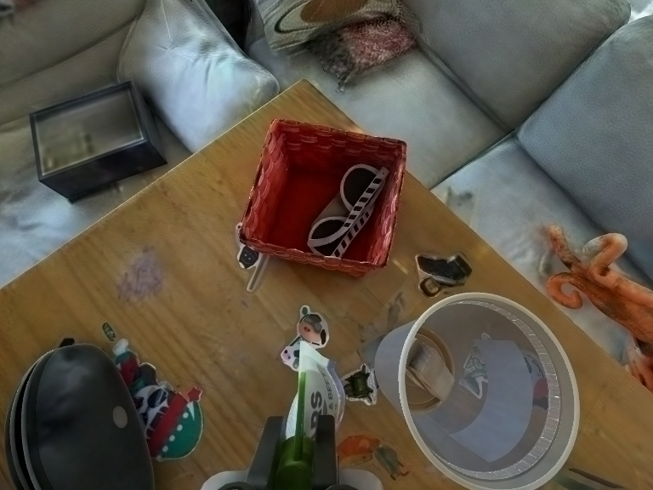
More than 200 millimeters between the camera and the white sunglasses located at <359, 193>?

yes

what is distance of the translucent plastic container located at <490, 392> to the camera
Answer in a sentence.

The camera is 268 millimeters from the translucent plastic container located at <490, 392>.

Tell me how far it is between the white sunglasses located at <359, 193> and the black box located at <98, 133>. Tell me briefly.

roughly 938 millimeters

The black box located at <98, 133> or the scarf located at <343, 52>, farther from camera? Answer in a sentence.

I think the scarf.

